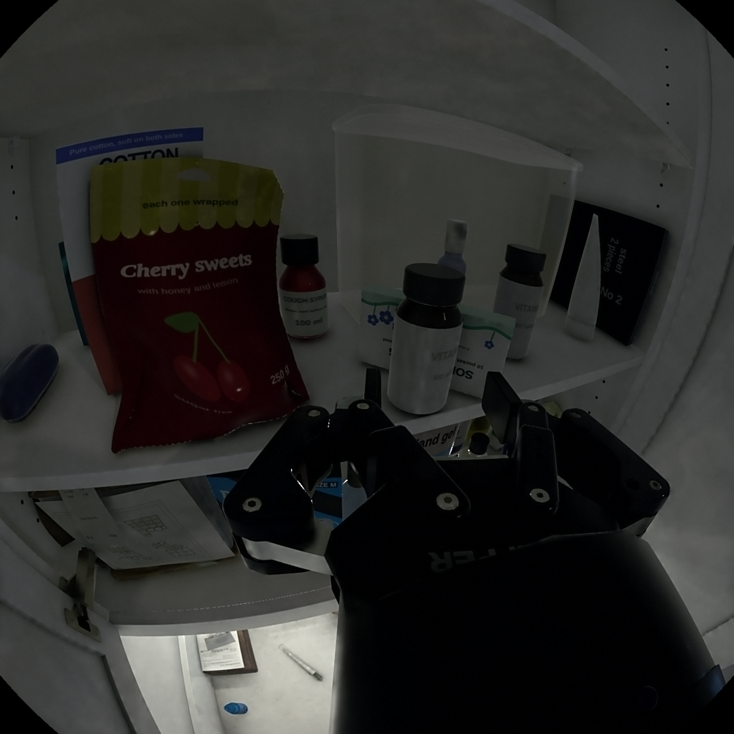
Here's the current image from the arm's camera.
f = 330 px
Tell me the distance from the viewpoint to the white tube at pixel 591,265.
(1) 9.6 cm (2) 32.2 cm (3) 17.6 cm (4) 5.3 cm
2
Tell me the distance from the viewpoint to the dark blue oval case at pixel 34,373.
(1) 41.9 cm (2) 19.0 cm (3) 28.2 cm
2
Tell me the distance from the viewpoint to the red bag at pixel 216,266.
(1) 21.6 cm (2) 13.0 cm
1
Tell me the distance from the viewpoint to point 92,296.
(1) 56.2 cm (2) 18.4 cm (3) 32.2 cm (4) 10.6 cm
2
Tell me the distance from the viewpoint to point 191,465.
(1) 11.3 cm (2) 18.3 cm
2
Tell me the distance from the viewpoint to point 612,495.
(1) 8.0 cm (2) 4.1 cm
1
